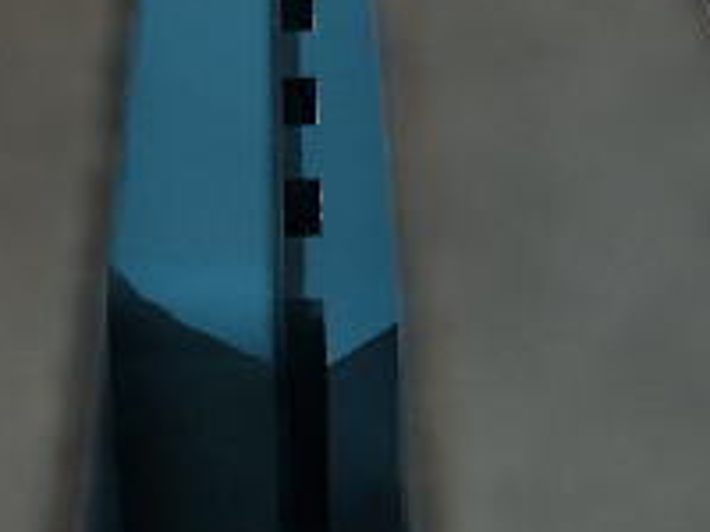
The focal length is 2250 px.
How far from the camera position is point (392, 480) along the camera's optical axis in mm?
40

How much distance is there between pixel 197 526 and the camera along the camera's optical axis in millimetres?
41

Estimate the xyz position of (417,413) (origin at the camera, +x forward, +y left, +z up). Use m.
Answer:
(0.035, -0.001, -0.002)

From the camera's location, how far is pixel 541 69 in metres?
0.043

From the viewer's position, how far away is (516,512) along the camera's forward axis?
0.032 metres

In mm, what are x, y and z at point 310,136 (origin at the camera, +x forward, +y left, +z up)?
(44, 1, 3)

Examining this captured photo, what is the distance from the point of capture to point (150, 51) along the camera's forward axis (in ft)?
0.148

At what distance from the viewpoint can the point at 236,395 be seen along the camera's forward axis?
39 mm

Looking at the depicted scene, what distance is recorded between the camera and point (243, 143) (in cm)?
4.2

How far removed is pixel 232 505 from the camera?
0.133 feet

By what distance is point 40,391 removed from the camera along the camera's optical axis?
3.5cm
